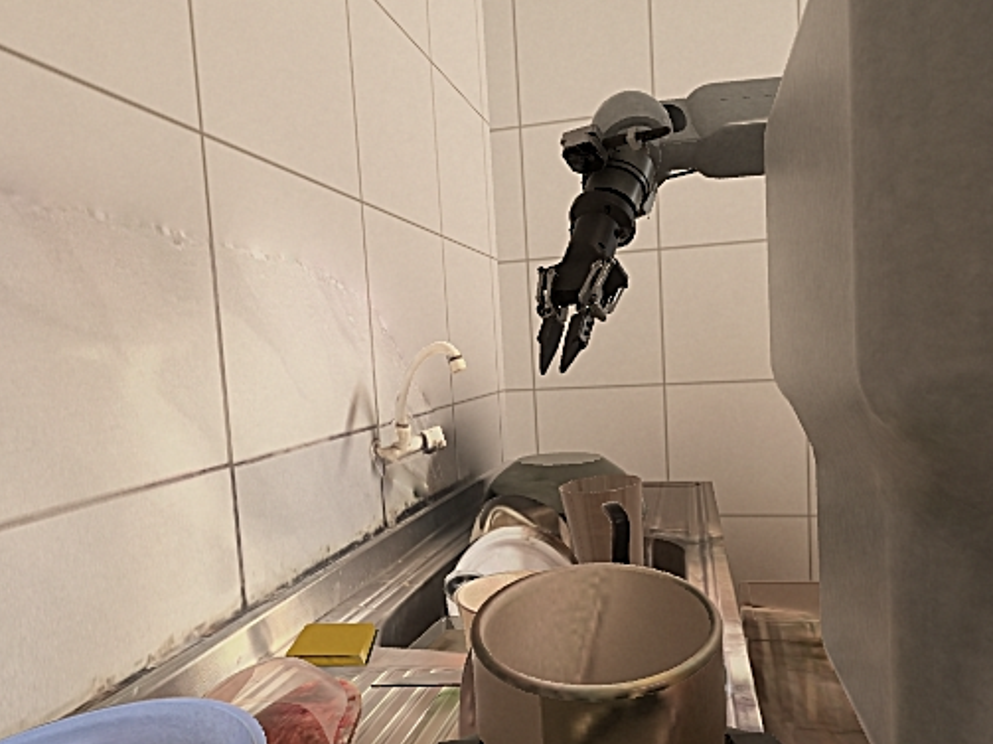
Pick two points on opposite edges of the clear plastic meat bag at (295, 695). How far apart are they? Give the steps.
Real span: about 9.7 cm
Edges: (237, 672), (343, 714)
Apparent span = sqrt((343 - 237)^2 + (714 - 672)^2) = 114 px
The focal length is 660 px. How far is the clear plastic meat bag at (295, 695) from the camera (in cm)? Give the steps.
Depth = focal length * real span / apparent span = 660 * 9.7 / 114 = 56.2 cm
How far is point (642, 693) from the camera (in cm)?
15.6
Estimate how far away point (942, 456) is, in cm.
19.9
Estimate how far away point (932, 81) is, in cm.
18.1
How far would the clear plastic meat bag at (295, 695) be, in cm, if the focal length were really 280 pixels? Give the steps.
Depth = focal length * real span / apparent span = 280 * 9.7 / 114 = 23.8 cm
